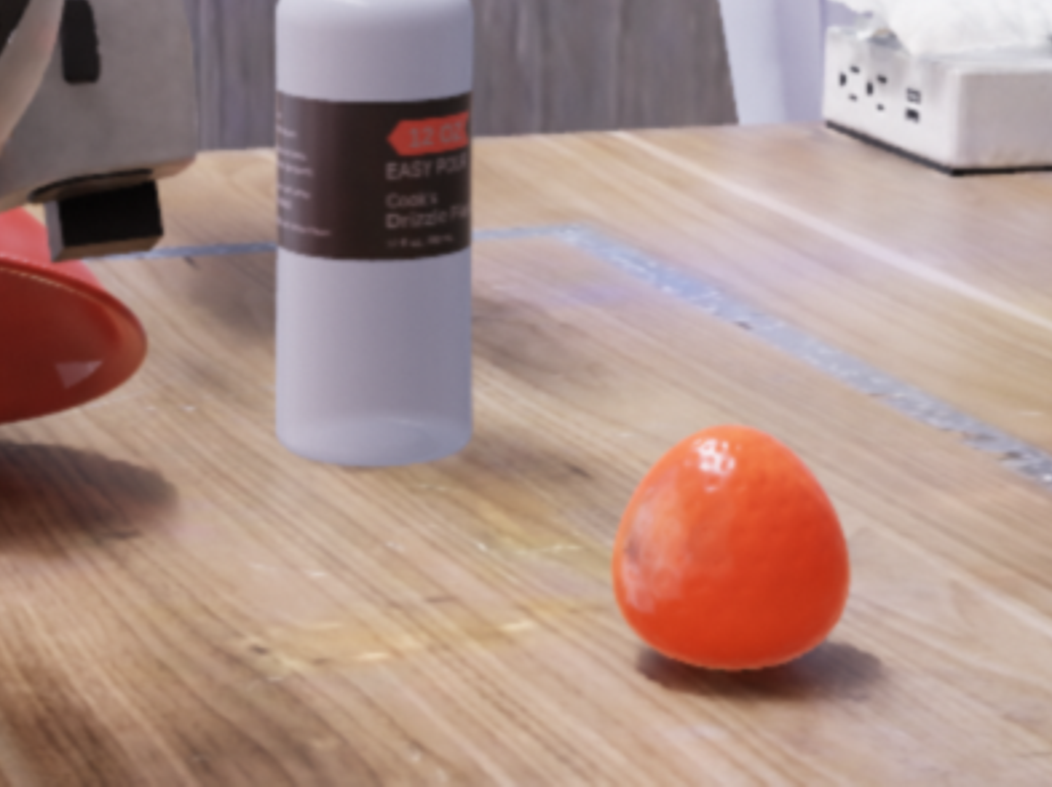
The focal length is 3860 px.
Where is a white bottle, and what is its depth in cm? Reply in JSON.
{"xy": [373, 220], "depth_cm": 115.7}
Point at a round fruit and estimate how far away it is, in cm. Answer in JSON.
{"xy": [758, 576], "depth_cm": 94.7}
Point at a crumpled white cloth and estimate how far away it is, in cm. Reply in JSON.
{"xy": [1034, 20], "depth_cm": 169.0}
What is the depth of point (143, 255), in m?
1.492
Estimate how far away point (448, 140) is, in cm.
116.4
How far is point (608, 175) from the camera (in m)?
1.667
